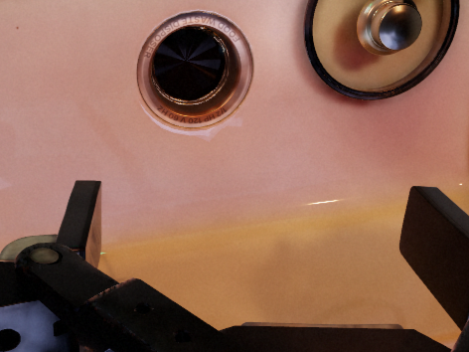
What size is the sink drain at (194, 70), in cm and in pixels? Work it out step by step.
Physical size ≈ 11.3 cm
Endpoints: (194, 11), (194, 127)
Size in the image = 127 - 11 = 116 px
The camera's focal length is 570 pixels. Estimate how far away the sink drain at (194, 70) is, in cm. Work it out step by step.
Distance from the camera = focal length · physical size / size in the image = 570 · 11.3 / 116 = 55.5 cm
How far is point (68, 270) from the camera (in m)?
0.109
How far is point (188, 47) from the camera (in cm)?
59.4
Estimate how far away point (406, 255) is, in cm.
16.1
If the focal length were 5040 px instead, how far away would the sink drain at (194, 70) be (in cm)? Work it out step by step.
Distance from the camera = focal length · physical size / size in the image = 5040 · 11.3 / 116 = 491.0 cm
